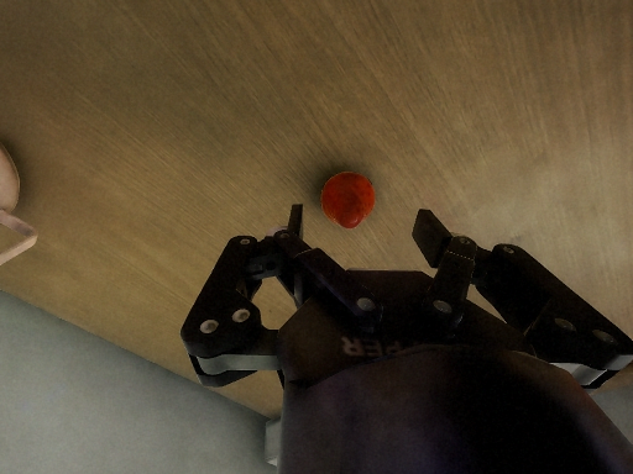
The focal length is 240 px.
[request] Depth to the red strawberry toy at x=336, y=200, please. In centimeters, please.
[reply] 17.6
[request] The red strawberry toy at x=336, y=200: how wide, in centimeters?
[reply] 4.2
